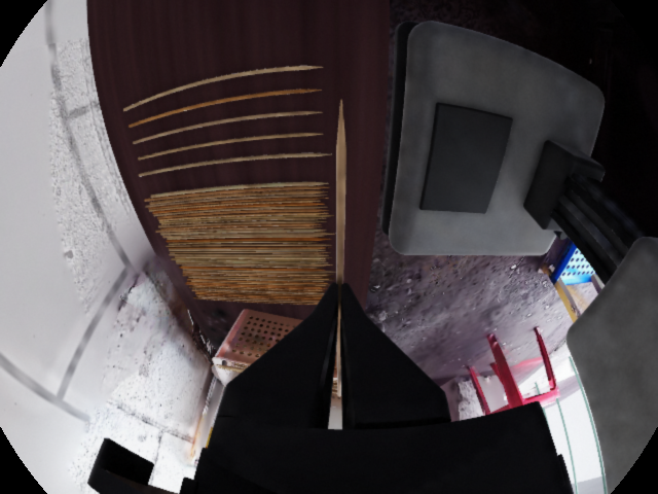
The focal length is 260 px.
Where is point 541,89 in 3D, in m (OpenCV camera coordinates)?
(0.368, -0.273, 0.278)

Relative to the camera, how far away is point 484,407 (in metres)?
1.15

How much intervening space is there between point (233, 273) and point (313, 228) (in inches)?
5.49

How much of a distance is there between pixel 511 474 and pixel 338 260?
9.0 centimetres

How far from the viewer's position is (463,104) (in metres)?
0.33

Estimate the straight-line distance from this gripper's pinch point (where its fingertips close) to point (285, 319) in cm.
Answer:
31.8

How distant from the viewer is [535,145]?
34.8 cm

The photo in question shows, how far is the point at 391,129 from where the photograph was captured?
472 millimetres

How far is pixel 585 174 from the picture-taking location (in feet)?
0.93

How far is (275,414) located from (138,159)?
317 millimetres

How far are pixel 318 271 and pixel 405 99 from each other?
315mm

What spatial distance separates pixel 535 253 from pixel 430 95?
1.620ft

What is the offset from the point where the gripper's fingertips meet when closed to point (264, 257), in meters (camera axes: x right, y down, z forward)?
(-0.088, -0.007, 0.206)

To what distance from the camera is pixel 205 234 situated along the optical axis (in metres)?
0.30

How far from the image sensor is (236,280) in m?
0.36

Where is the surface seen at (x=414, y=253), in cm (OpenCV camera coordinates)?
(18.6, 1.4, 53.7)

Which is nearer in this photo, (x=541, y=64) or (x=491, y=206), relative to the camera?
(x=541, y=64)

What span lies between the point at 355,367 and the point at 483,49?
452 mm

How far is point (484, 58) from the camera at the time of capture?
0.886ft

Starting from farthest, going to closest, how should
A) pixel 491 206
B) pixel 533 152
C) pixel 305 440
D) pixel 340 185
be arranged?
pixel 491 206
pixel 533 152
pixel 340 185
pixel 305 440

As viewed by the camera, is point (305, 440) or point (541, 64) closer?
point (305, 440)

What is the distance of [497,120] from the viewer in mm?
328

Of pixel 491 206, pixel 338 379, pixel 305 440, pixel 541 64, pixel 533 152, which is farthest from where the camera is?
pixel 491 206

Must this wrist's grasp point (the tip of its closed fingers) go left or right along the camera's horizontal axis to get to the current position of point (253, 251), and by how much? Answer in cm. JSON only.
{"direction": "left", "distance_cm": 10.2}

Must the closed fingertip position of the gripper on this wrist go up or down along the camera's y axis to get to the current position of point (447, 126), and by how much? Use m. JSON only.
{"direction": "up", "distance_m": 0.212}

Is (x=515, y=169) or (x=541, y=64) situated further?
(x=515, y=169)

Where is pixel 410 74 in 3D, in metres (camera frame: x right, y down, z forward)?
(0.129, -0.271, 0.330)
